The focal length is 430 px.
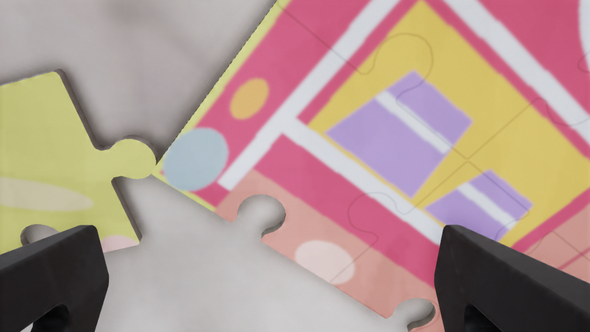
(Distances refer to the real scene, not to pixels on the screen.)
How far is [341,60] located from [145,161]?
49mm

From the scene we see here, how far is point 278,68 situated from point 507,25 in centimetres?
4.5

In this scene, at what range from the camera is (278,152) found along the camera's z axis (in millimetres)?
96

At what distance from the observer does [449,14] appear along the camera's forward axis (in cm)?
8.2

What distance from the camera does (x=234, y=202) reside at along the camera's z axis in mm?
102

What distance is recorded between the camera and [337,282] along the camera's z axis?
4.49 inches

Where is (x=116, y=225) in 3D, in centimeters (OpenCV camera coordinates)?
(-4.4, 1.5, 10.6)

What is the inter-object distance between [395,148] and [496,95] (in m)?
0.023

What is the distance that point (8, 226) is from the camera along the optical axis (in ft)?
0.348

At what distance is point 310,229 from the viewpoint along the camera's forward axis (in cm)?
10.6

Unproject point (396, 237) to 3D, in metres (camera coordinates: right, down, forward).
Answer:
(0.025, 0.018, 0.107)

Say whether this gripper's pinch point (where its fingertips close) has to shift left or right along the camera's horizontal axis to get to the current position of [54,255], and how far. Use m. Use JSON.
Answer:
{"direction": "left", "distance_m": 0.032}

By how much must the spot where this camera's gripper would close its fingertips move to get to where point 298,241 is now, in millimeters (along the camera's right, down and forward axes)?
(6, 2, 24)

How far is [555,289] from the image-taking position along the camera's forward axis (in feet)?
0.160

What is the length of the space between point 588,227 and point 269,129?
0.081 meters

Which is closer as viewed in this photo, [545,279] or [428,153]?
[545,279]

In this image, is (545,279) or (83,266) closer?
(545,279)

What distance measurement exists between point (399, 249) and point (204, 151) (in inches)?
2.13

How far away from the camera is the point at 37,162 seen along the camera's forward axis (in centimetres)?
9.7

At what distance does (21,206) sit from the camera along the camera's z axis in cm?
10.3

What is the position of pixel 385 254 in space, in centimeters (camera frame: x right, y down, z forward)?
(2.3, 2.2, 11.0)

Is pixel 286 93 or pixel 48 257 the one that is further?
pixel 286 93

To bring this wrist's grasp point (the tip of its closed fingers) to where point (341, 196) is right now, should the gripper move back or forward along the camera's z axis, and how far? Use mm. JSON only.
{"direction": "forward", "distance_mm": 18}

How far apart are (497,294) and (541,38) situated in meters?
0.053

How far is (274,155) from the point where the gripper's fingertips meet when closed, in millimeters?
23
